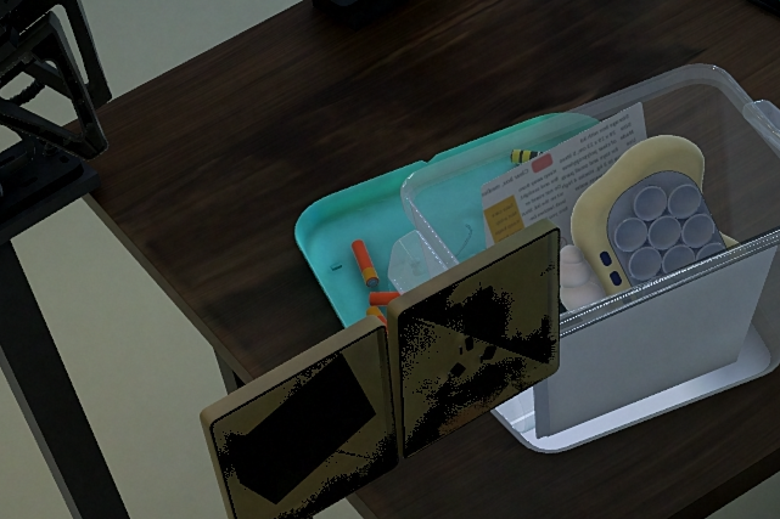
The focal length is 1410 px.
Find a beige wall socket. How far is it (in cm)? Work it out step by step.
Pixel: (313, 432)
Opposite edges: (219, 485), (559, 289)
Apparent size = sqrt((559 - 219)**2 + (485 - 289)**2) = 392 px
True size ~ 17.5 cm
Distance from the camera = focal length * true size / apparent size = 1410 * 17.5 / 392 = 62.9 cm
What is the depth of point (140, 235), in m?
1.090
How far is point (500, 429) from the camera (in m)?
0.885
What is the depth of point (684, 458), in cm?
83.9
